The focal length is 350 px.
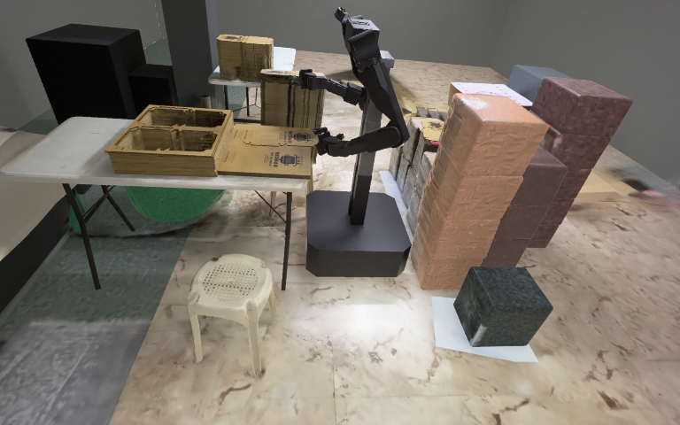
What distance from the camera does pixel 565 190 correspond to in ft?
7.31

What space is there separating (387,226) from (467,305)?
637mm

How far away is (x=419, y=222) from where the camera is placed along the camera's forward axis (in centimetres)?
214.4

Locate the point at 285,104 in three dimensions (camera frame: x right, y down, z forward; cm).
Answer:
(-32.4, -64.1, 209.6)

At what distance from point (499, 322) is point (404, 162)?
1523 mm

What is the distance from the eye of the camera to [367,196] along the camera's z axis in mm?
2020

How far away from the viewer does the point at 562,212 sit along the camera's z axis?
7.657ft

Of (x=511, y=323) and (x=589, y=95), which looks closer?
(x=511, y=323)

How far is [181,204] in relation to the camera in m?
2.25

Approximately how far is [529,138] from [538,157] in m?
0.50

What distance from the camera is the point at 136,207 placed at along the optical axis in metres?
2.35

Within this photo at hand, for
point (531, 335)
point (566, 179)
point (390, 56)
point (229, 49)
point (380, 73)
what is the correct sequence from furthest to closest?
point (229, 49) > point (566, 179) > point (531, 335) > point (390, 56) > point (380, 73)

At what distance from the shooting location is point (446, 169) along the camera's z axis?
1.79 m

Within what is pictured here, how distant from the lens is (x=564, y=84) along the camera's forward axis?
201.2cm

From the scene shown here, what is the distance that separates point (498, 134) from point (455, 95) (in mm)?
342

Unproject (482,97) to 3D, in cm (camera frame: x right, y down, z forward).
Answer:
(68.5, -55.3, 169.6)

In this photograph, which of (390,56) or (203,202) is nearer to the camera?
(390,56)
